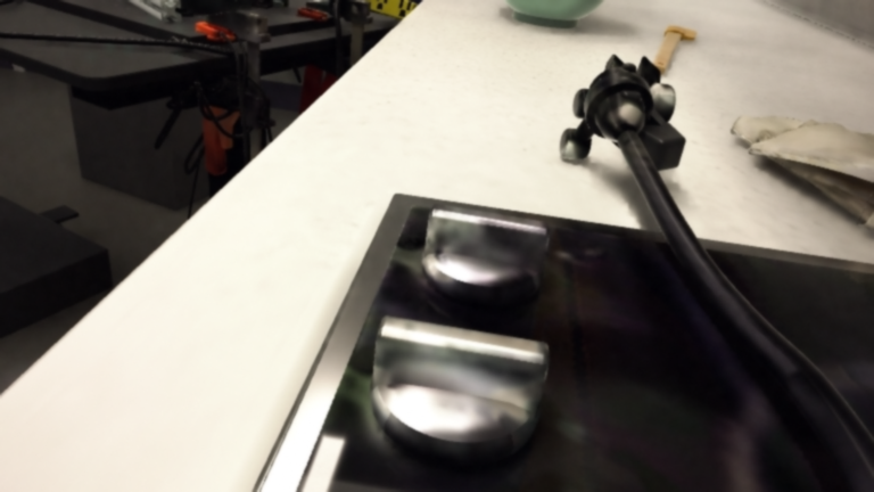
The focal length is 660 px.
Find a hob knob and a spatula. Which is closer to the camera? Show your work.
Hob knob: pixel (454, 248), depth: about 22.5 cm
Spatula: pixel (662, 52), depth: about 64.4 cm
Comparison: 22.5 < 64.4
Closer: hob knob
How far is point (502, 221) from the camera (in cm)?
22.1
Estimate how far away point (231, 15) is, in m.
0.776
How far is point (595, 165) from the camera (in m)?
0.362
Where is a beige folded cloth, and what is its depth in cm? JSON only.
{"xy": [848, 172], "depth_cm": 32.9}
